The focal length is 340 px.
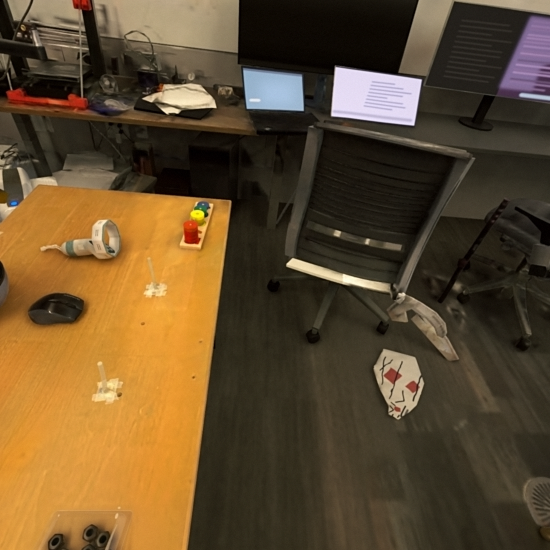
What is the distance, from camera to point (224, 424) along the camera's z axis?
1312 mm

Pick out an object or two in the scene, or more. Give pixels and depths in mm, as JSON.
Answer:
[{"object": "laptop", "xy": [287, 117], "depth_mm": 1671}, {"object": "chair", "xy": [397, 204], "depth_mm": 1120}, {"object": "black mouse", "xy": [63, 305], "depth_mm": 691}, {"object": "white handheld controller", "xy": [84, 245], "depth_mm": 819}, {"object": "filament printer", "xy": [71, 84], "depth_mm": 1528}]

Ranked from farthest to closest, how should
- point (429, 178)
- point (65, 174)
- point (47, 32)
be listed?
point (65, 174) → point (47, 32) → point (429, 178)

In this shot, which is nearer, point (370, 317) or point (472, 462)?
point (472, 462)

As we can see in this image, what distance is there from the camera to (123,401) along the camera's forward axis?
1.953ft

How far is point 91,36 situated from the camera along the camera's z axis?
151.3 cm

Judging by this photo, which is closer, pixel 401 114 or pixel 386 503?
pixel 386 503

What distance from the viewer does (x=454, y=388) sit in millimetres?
1543

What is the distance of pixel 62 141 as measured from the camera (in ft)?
7.182

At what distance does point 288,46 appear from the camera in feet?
5.595

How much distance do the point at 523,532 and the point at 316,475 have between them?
2.381 feet

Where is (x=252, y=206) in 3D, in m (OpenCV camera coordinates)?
(-0.167, -0.494, 2.452)

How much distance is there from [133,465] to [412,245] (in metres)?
1.097

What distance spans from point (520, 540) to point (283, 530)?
0.806 m

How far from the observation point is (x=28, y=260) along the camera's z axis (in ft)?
2.670

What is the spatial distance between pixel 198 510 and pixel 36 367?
79.1cm

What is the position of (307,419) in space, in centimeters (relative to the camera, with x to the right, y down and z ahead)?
(13.3, 58.2, 136.4)

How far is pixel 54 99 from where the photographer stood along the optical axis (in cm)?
151.9
